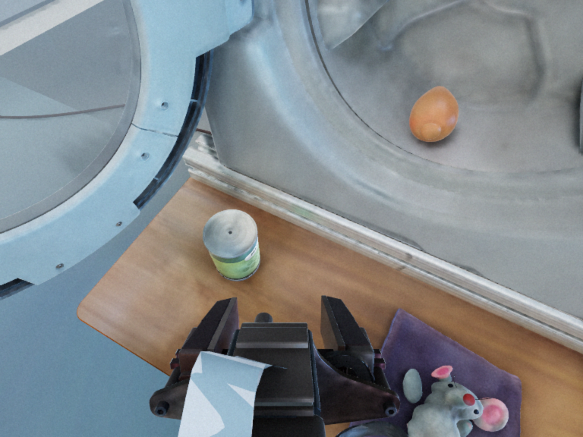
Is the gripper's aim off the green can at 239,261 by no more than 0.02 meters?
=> No.
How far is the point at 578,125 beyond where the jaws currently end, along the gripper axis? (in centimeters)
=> 4.1 centimeters along the approach axis.
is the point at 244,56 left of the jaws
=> Yes.
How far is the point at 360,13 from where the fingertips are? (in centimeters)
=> 19.6 centimeters in a straight line.
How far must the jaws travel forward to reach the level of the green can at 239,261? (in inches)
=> About 2.1 inches, forward only.
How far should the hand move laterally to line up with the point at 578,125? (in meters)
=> 0.198 meters to the right to line up with the point at 578,125.
